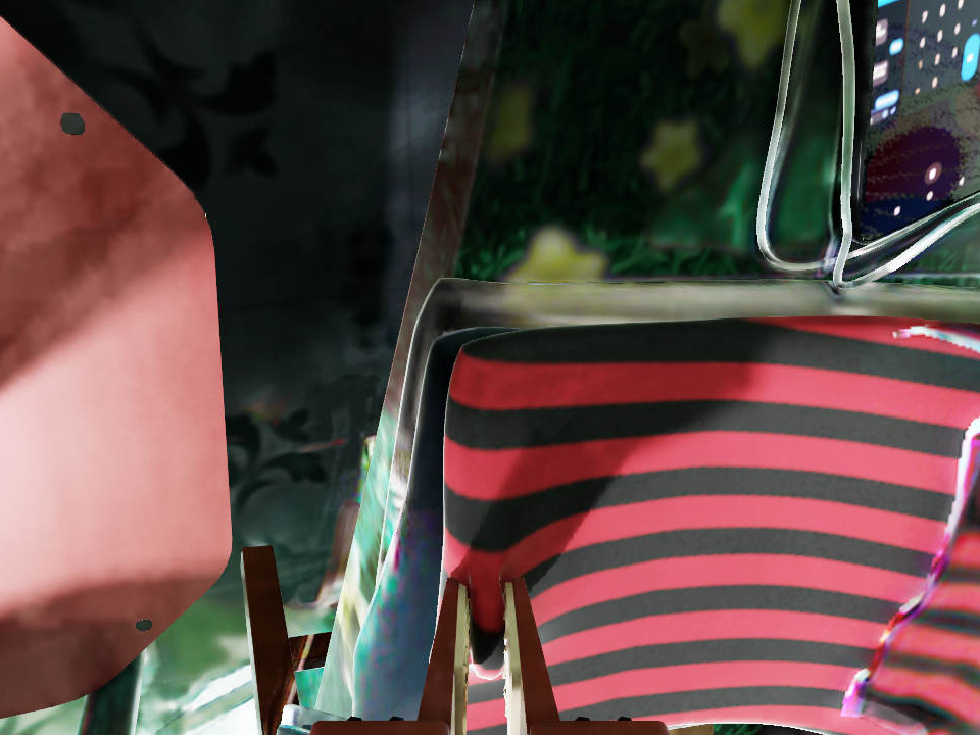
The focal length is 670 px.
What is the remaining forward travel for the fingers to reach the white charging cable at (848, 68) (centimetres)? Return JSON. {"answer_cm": 6.4}
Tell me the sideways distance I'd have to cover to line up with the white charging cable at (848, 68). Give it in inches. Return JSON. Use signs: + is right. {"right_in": 4.8}
